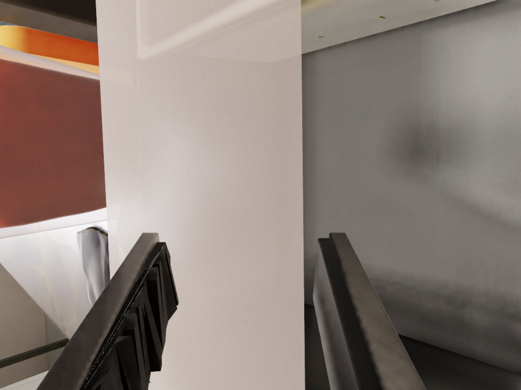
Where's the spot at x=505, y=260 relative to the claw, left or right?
Right.
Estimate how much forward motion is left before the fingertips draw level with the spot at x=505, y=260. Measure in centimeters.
3.3 cm.
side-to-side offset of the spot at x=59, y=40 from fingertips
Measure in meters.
Left 0.149 m.
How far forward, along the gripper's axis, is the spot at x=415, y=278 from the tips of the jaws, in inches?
1.9 in.
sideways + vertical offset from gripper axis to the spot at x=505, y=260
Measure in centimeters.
Right 9.2 cm and down 2.1 cm.
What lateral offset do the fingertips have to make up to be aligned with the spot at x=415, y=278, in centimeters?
Right 7.0 cm.
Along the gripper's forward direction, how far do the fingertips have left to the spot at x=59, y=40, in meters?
0.221 m.
